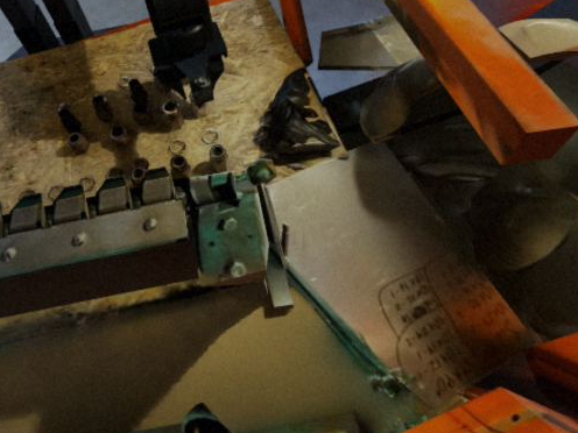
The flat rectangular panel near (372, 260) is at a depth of 65.7 centimetres.
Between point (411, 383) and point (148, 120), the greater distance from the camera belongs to point (148, 120).
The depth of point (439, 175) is 79.1 centimetres.
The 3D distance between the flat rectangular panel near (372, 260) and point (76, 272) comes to 37.2 centimetres.
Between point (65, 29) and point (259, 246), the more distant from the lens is point (65, 29).
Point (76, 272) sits 44.9 centimetres from the camera.
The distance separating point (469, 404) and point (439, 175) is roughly 38.4 centimetres.
